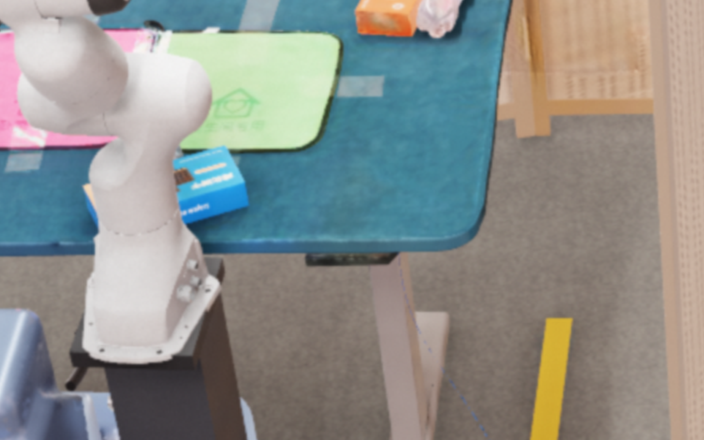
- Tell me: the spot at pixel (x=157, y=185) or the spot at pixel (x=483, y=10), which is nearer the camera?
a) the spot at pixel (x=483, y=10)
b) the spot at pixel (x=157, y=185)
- b
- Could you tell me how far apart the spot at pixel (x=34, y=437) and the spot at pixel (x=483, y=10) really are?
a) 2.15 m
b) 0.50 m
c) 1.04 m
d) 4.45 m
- c
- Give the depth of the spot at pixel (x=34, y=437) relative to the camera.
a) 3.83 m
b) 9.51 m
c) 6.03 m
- a
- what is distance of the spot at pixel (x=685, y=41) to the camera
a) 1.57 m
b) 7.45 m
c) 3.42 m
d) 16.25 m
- c
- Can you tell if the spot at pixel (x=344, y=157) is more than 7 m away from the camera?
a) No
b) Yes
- a
